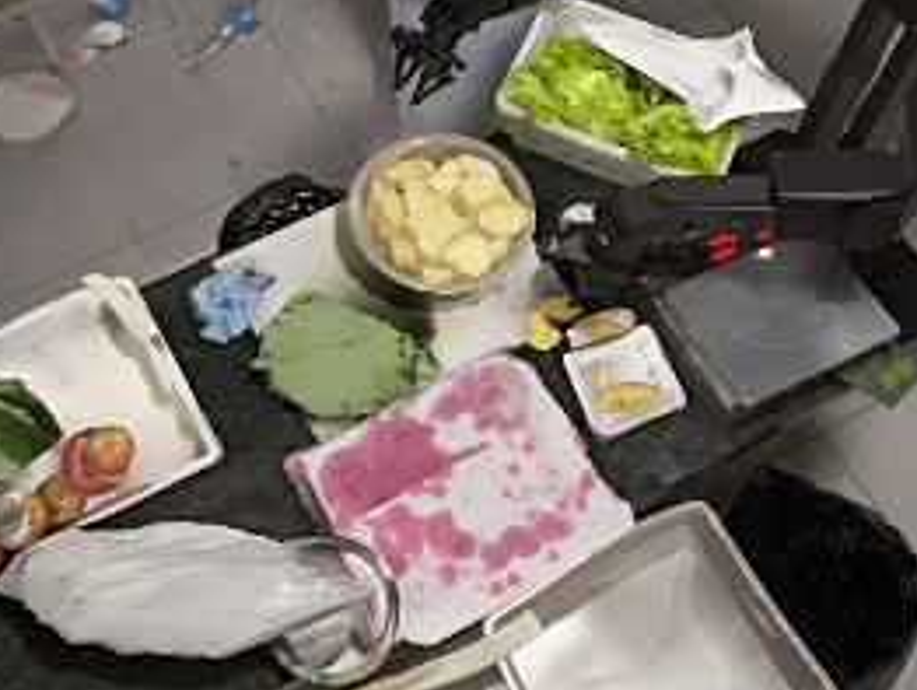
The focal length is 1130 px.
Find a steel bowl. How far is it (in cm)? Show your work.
Pixel: (365, 222)
Edges: (346, 213), (534, 213)
Size in pixels = 534 − 346 = 188 px
Real size ≈ 30.4 cm
Depth = focal length × real size ÷ size in pixels = 1130 × 30.4 ÷ 188 = 182.7 cm
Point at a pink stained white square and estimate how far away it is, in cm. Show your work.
Pixel: (484, 436)
Edges: (371, 546), (576, 431)
Size in pixels = √((576 − 371)² + (546 − 431)²) = 235 px
Real size ≈ 35.9 cm
Depth = focal length × real size ÷ size in pixels = 1130 × 35.9 ÷ 235 = 172.6 cm
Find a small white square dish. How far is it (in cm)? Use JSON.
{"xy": [624, 366], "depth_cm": 179.7}
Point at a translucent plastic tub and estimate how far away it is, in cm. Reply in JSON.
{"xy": [645, 593], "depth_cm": 176.9}
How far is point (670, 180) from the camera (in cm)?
155.0
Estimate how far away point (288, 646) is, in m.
1.59
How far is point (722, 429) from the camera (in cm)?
173.6
